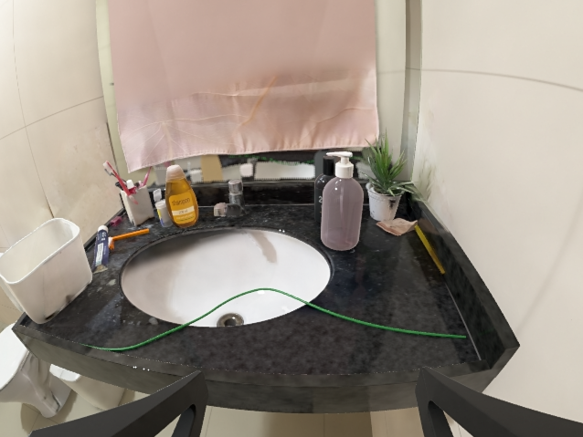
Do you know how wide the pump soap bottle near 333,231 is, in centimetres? About 7.1 cm.
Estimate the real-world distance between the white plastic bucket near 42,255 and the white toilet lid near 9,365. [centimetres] About 93.5 cm.
